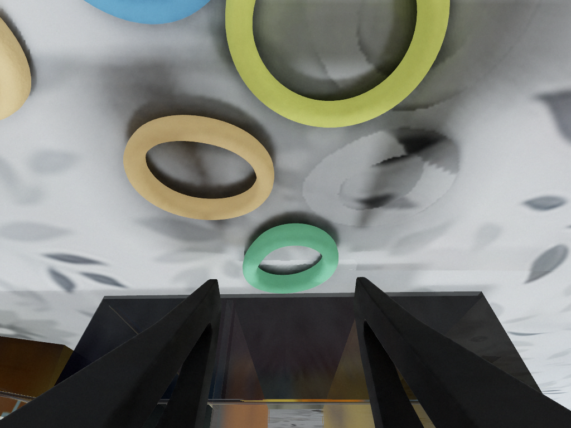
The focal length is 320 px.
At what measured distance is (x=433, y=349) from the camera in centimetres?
6.5

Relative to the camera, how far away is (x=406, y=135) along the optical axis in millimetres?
88

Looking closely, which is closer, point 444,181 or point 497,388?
point 497,388

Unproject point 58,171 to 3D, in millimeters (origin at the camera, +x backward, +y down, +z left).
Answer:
(-98, -13, 69)

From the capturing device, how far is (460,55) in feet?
0.236

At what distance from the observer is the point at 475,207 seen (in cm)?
11.0

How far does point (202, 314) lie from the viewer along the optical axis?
9.2 centimetres

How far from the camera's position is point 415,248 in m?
0.129

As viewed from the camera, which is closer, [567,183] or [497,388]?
[497,388]

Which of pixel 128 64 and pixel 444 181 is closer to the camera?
pixel 128 64

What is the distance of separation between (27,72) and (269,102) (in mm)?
54

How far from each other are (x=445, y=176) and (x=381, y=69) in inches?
1.70

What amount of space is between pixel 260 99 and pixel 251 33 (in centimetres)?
1.3

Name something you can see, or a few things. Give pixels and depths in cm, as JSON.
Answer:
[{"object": "green hair tie", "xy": [324, 246], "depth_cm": 11.4}, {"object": "yellow ring", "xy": [352, 112], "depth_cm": 7.5}, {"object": "light orange hair tie", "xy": [239, 204], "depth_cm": 10.0}]

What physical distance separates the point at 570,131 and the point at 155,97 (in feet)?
0.361

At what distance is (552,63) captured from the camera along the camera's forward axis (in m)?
0.073

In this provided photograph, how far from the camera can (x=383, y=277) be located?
0.146 meters

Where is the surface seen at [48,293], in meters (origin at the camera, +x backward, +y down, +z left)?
(-0.157, 0.039, 0.116)
